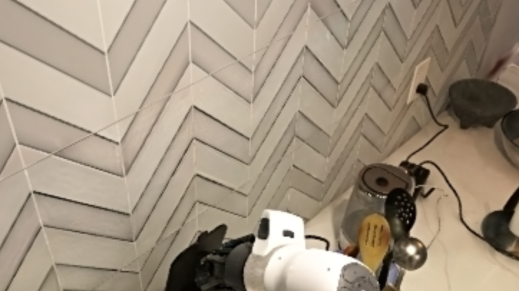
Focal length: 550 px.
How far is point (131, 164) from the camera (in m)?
0.868
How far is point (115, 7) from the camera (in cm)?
70.7
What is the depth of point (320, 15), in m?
1.061
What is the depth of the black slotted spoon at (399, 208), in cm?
112.5
